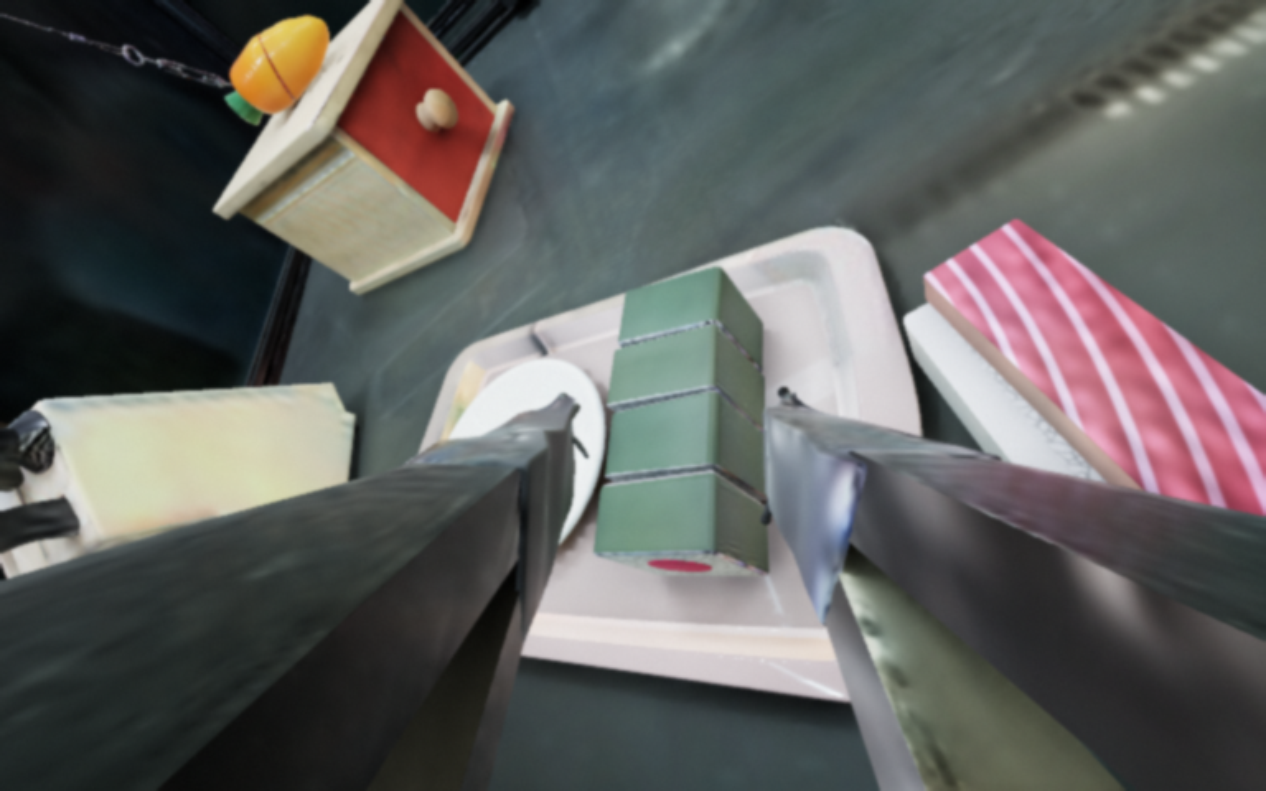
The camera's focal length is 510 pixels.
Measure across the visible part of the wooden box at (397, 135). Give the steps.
Real size ≈ 18.6 cm
Endpoints: (318, 261), (450, 54)
Size in the image = √((450 - 318)² + (261 - 54)²) = 246 px
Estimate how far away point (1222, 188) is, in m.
0.128
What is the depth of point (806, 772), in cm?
12.5
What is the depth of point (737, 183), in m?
0.230
